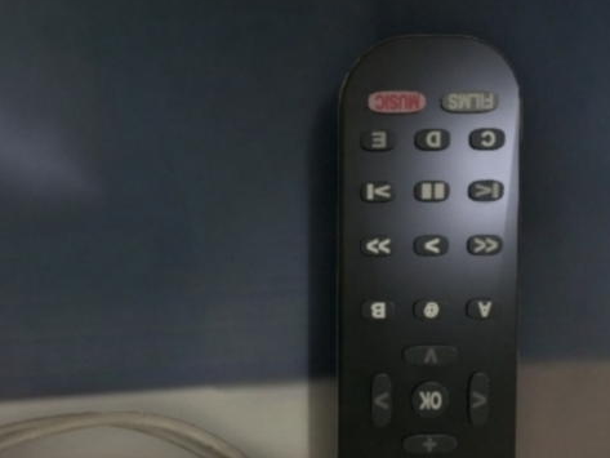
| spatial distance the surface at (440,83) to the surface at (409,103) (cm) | 1.1 |
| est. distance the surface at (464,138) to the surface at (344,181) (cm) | 3.5 |
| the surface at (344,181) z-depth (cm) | 11.5 |
